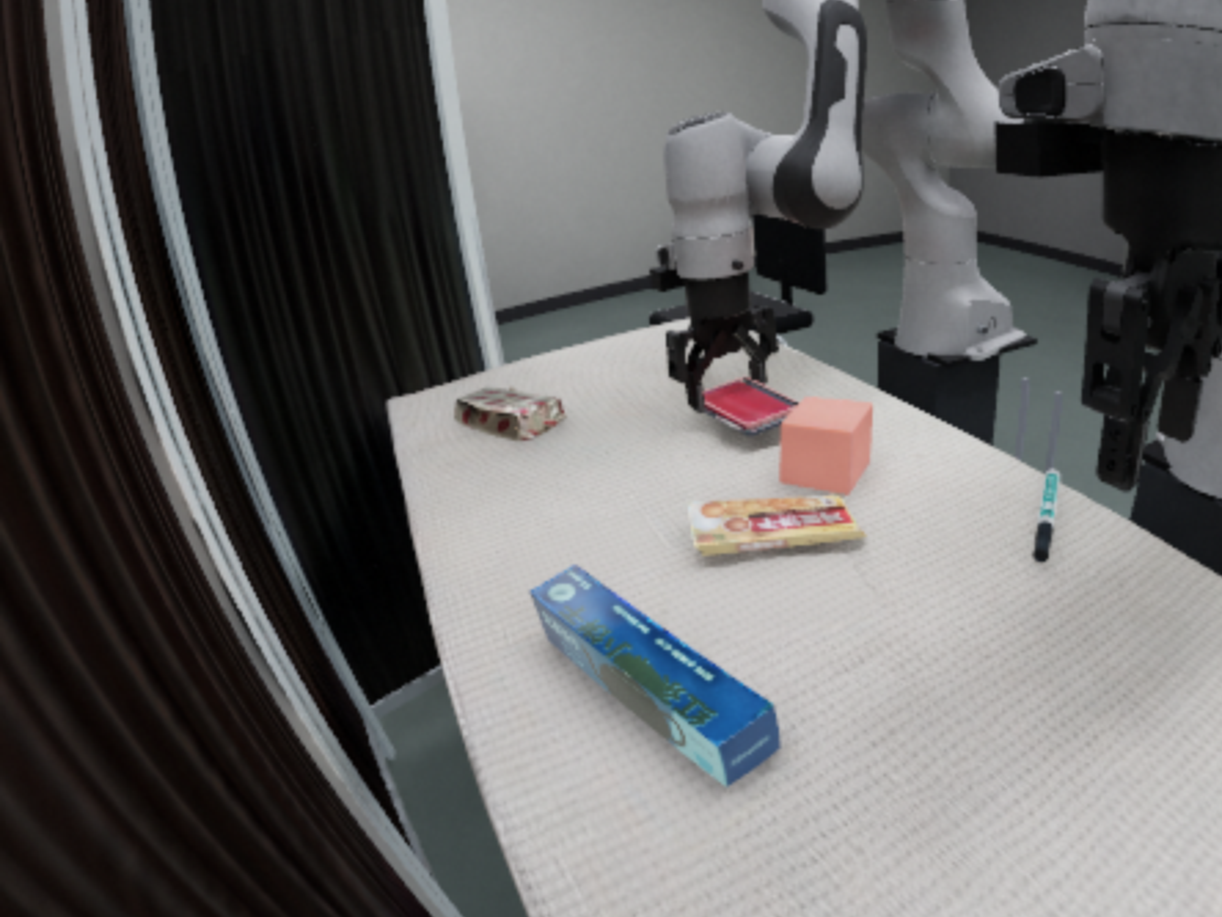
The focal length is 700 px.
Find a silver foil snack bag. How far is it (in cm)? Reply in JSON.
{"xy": [529, 417], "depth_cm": 86.7}
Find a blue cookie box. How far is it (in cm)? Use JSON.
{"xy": [730, 739], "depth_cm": 37.7}
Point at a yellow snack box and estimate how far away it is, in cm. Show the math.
Position in the image: (725, 527)
Endpoints: (691, 529), (855, 520)
Size in the image = √((855 - 691)² + (529 - 520)²) = 164 px
Physical size ≈ 14.6 cm
Distance = focal length · physical size / size in the image = 700 · 14.6 / 164 = 62.3 cm
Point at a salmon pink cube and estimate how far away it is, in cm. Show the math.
Position in the image: (813, 444)
Endpoints: (822, 490), (830, 399)
Size in the image = √((830 - 822)² + (490 - 399)²) = 91 px
Physical size ≈ 9.3 cm
Distance = focal length · physical size / size in the image = 700 · 9.3 / 91 = 71.5 cm
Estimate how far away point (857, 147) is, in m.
0.664
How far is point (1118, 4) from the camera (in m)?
0.205
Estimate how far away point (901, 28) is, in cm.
78.0
